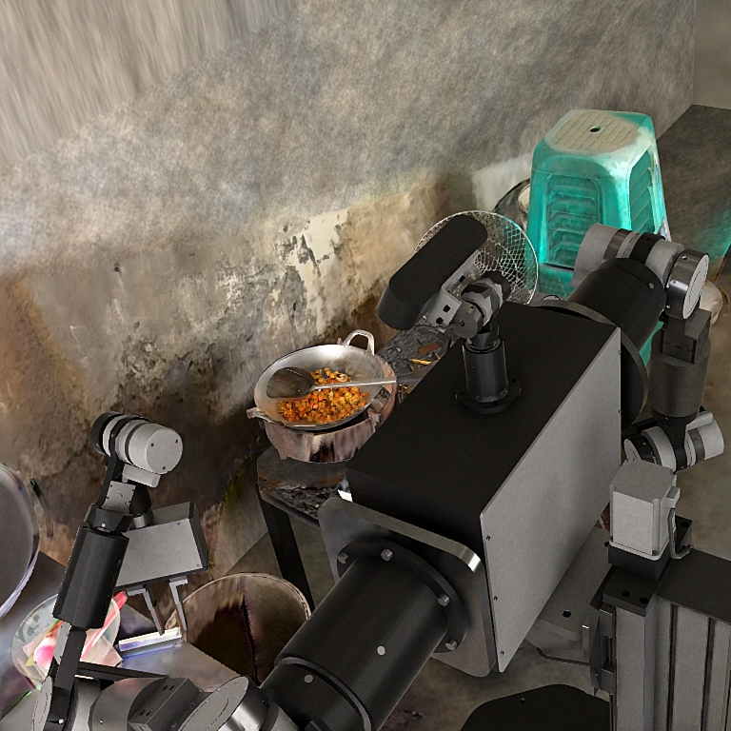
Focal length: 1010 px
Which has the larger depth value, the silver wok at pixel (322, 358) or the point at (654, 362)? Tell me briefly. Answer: The silver wok at pixel (322, 358) is deeper.
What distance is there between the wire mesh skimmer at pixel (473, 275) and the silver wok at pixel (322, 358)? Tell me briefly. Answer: They're about 0.52 metres apart.
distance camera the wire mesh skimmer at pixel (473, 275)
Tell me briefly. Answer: Approximately 2.52 metres.
